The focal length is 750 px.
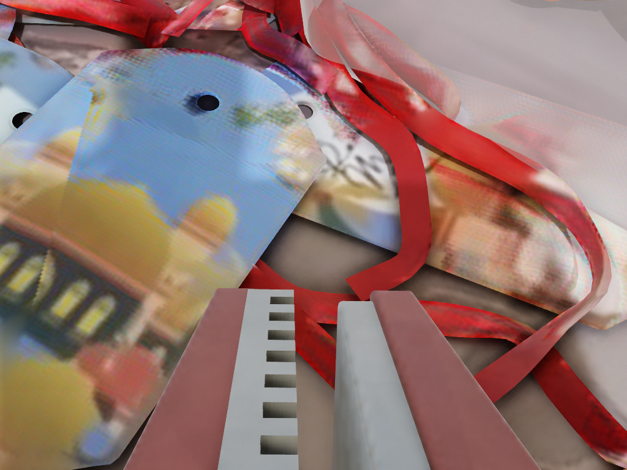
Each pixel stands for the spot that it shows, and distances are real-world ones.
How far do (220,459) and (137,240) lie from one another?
11.0 cm

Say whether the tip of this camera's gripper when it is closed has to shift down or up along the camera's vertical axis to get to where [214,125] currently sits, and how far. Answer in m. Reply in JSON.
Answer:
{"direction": "up", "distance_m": 0.038}

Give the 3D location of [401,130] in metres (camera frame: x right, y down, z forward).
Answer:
(0.019, -0.022, 0.159)

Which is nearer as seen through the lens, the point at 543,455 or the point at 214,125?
the point at 543,455

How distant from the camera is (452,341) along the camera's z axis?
14.1cm

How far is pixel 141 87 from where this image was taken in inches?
6.53

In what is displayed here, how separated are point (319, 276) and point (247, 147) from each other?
0.033 meters

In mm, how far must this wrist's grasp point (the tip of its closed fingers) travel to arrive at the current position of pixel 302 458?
61

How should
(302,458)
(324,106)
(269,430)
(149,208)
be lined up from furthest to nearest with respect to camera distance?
(324,106)
(149,208)
(302,458)
(269,430)

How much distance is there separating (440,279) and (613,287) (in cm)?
3.4

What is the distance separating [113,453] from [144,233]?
0.043m

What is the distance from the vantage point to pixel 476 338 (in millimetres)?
141

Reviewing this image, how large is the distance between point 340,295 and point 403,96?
48mm

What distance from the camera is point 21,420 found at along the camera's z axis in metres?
0.122

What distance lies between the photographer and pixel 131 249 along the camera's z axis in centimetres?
14.2

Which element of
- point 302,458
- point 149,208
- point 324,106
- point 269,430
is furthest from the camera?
point 324,106

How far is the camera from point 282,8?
0.188m

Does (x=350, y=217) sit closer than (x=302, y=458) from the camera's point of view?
No

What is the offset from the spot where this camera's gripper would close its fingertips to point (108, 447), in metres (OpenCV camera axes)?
(-0.033, 0.020, 0.052)

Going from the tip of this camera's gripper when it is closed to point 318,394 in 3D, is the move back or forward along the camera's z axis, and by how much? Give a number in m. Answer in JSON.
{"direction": "forward", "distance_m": 0.064}

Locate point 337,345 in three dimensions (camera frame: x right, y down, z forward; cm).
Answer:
(0.2, 1.0, 6.6)

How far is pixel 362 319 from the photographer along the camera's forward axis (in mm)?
62

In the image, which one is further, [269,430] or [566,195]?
[566,195]

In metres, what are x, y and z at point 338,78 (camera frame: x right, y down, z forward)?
(0.006, -0.035, 0.171)

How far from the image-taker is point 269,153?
0.525 ft

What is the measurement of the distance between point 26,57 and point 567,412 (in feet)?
0.441

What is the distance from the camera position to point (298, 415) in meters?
0.131
